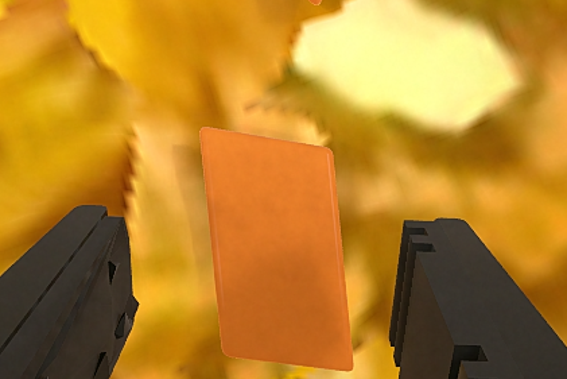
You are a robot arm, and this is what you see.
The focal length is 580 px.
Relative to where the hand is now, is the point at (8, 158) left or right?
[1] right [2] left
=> 2
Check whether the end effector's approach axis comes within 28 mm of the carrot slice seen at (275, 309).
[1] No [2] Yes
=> 2
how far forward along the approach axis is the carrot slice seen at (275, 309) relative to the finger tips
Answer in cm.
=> 1.2 cm
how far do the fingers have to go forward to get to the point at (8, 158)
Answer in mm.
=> 18 mm
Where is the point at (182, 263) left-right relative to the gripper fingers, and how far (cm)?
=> left 1.4 cm
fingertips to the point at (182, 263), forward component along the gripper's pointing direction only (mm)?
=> 18 mm
